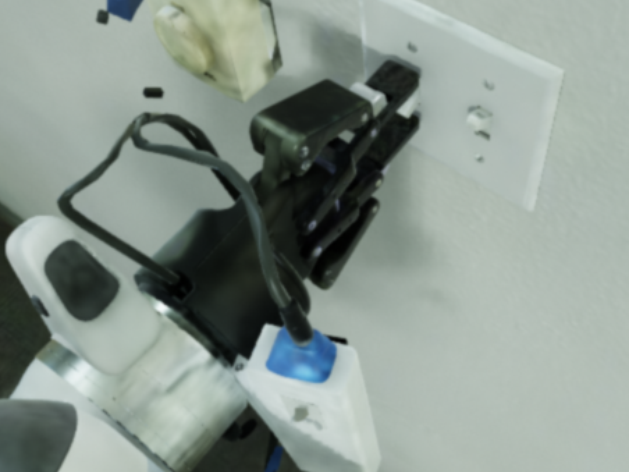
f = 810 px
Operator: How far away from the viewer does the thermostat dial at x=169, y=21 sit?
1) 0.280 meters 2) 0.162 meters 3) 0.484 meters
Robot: 3
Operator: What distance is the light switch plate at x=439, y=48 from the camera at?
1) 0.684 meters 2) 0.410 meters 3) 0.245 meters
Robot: 2
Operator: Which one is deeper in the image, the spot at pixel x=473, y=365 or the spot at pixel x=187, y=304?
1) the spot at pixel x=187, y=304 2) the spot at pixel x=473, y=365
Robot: 2
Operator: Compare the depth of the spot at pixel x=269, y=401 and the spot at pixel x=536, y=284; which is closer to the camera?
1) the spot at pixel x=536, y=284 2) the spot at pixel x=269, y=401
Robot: 2
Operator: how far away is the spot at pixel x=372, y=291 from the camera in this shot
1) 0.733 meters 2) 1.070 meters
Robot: 1
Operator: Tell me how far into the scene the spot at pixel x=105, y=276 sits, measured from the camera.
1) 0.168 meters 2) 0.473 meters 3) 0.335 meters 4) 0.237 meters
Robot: 3
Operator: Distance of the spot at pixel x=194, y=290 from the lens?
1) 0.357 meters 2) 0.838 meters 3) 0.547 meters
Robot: 1
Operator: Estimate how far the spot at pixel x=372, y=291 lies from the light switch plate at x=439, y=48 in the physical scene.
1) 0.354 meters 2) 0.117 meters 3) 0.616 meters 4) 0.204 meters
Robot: 1
